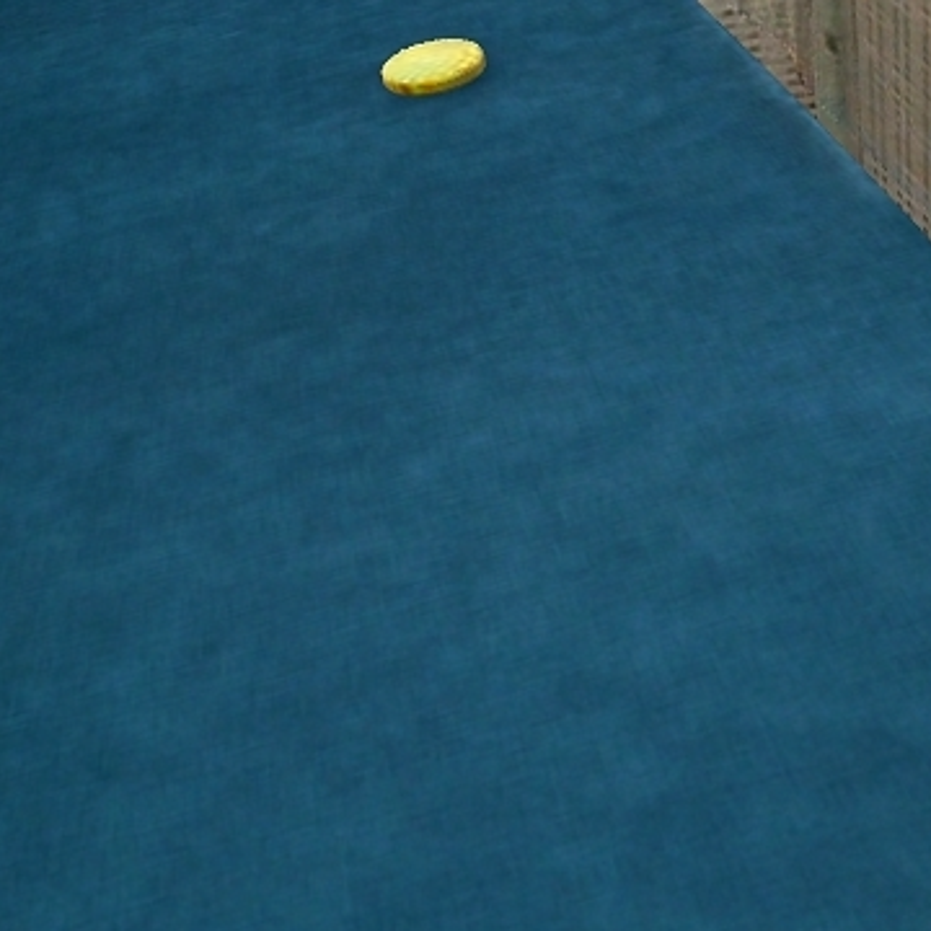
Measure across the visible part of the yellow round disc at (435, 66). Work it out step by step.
True span ~ 4.8 cm
Endpoints: (383, 80), (483, 55)
Span in the image = sqrt((483 - 383)**2 + (80 - 55)**2) = 103 px
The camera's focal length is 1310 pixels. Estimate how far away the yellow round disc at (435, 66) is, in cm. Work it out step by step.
Distance = focal length * true span / span in the image = 1310 * 4.8 / 103 = 61.0 cm
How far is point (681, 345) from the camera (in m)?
0.414
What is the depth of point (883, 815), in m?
0.271
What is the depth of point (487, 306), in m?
0.448
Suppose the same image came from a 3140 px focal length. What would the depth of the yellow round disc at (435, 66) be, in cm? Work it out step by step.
Distance = focal length * true span / span in the image = 3140 * 4.8 / 103 = 146.3 cm
